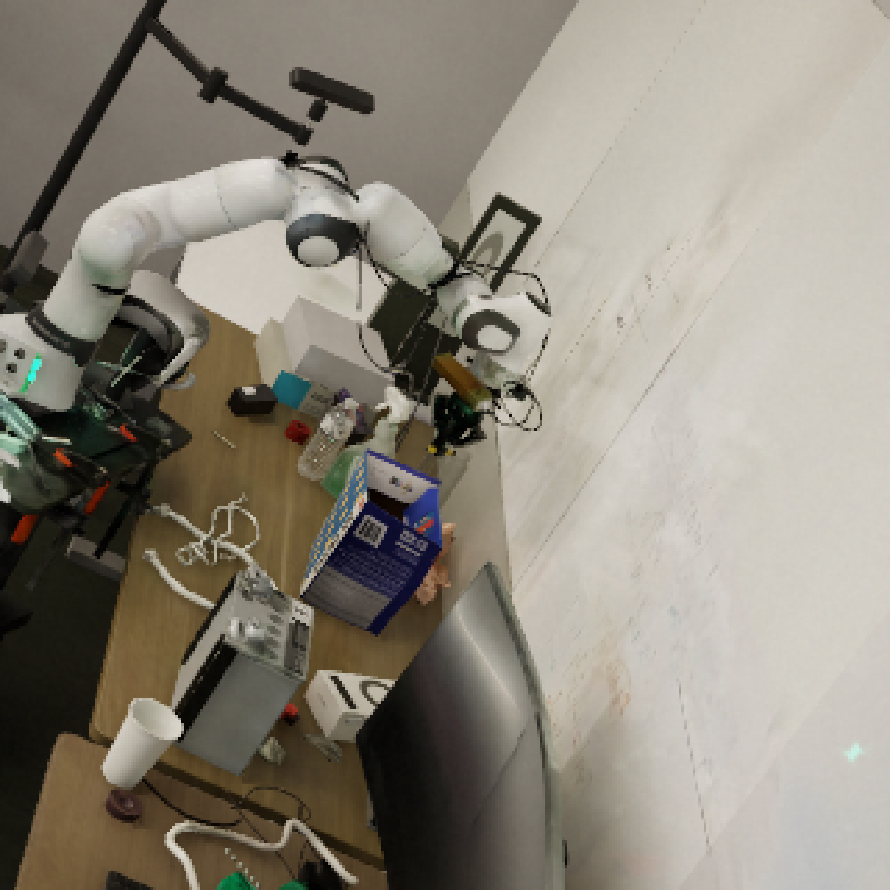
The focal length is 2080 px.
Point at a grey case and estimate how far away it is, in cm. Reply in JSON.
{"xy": [223, 705], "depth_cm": 318.7}
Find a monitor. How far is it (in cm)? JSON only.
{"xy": [432, 777], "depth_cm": 290.1}
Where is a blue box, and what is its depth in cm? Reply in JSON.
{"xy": [362, 560], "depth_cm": 382.5}
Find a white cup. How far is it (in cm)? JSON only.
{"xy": [126, 755], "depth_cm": 301.8}
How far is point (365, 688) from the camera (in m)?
3.574
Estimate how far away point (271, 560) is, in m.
3.906
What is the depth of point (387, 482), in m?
4.005
